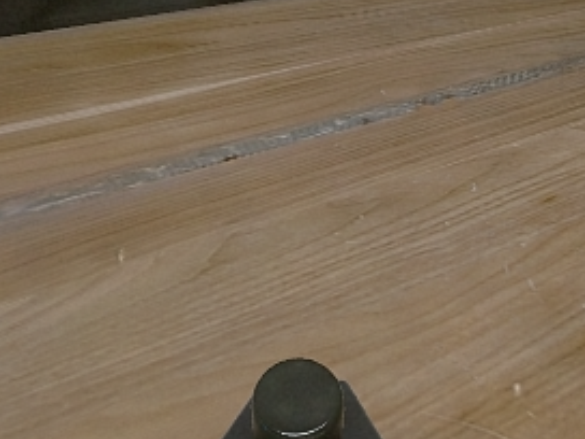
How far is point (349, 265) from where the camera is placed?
0.906 feet

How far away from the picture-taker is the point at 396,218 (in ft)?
0.996

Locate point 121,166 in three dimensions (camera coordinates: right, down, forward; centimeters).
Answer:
(-11.5, -3.6, 34.2)

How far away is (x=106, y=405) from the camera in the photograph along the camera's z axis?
22.0 cm

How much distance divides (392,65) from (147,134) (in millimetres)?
230

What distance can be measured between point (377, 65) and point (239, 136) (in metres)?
0.165

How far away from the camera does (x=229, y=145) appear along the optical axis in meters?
0.360

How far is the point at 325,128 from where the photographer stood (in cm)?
37.6

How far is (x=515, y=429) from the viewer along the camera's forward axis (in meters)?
0.208

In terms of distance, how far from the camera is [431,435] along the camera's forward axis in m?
0.207

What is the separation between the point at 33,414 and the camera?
0.218 m

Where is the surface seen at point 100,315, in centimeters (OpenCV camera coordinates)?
(-9.6, 4.8, 25.4)

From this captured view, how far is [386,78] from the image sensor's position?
1.421 feet

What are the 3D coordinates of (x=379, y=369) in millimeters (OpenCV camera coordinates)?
(42, 70, 230)

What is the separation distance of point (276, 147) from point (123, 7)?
0.293 meters

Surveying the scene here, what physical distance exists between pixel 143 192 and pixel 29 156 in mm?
95

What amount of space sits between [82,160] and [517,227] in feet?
0.955
